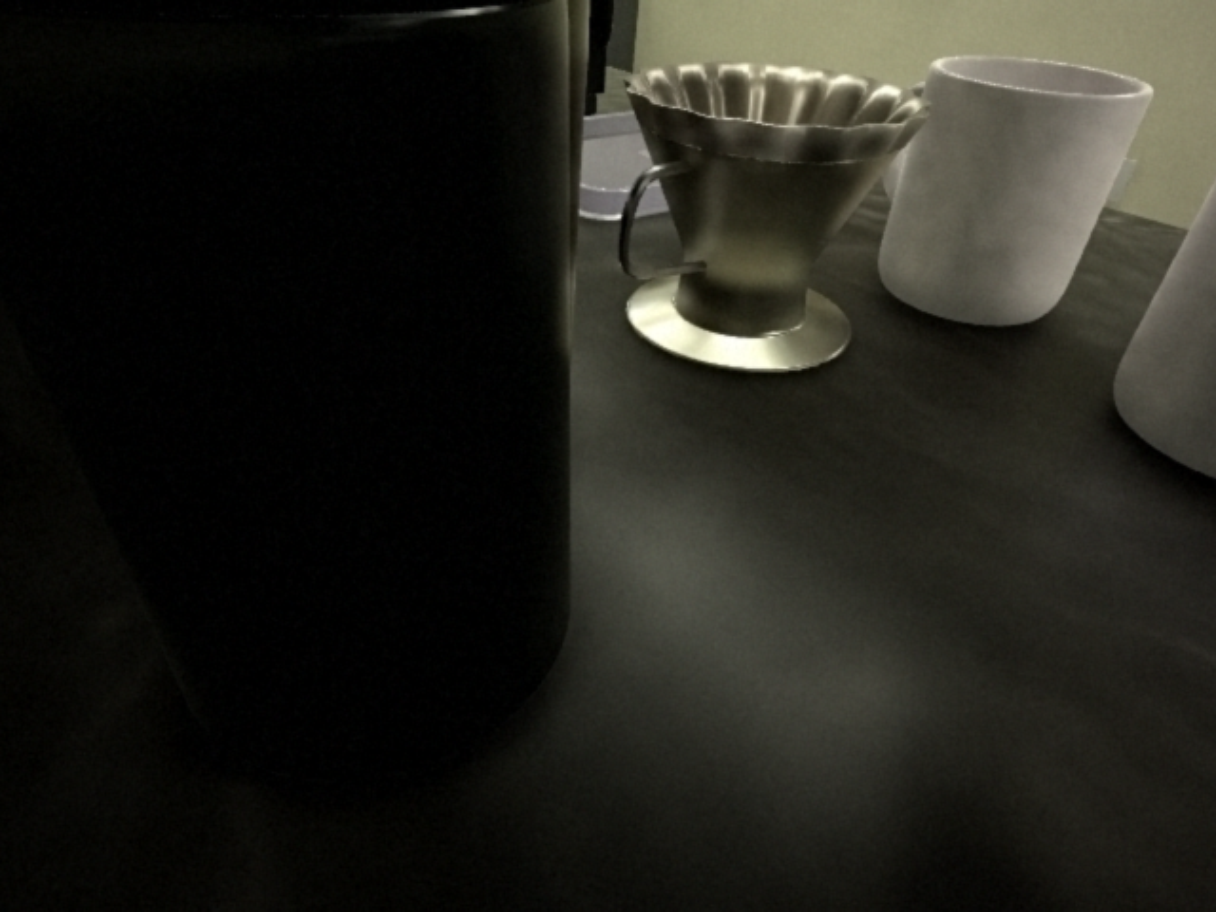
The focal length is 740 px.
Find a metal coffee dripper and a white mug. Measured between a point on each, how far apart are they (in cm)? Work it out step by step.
Metal coffee dripper: pixel (741, 166), depth ~ 22.7 cm
White mug: pixel (990, 185), depth ~ 27.5 cm
Difference in the image plane ~ 10.1 cm
Depth difference = 27.5 - 22.7 = 4.8 cm
Total distance = sqrt(difference in the image plane**2 + depth difference**2) = sqrt(10.1**2 + 4.8**2) = 11.2 cm
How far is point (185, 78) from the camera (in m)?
0.07
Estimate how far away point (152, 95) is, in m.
0.07
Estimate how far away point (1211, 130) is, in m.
1.88
